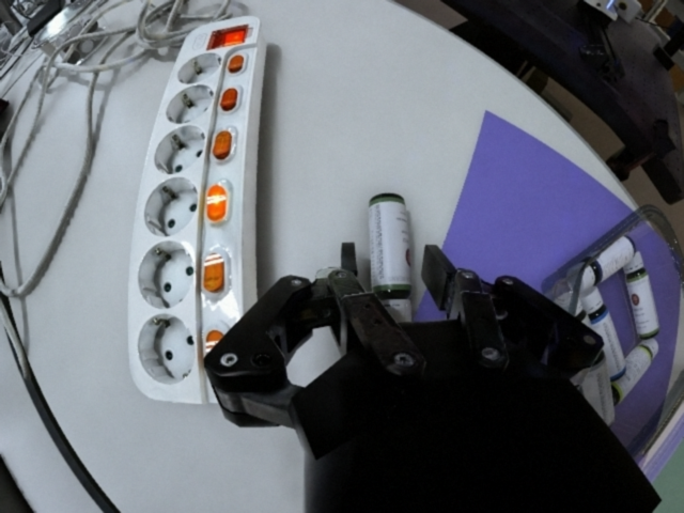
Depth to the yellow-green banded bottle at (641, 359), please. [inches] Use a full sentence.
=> The distance from the camera to the yellow-green banded bottle at (641, 359) is 5.9 in.
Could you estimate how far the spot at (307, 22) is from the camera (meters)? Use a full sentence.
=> The estimated depth of the spot at (307, 22) from the camera is 0.256 m.
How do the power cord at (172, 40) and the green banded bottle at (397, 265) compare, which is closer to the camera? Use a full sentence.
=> Of the two, the power cord at (172, 40) and the green banded bottle at (397, 265), the one nearest the camera is the green banded bottle.
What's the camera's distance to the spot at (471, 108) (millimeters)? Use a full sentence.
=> From the lens, the spot at (471, 108) is about 229 mm away.
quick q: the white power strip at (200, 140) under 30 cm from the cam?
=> Yes
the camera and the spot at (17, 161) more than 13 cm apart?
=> Yes
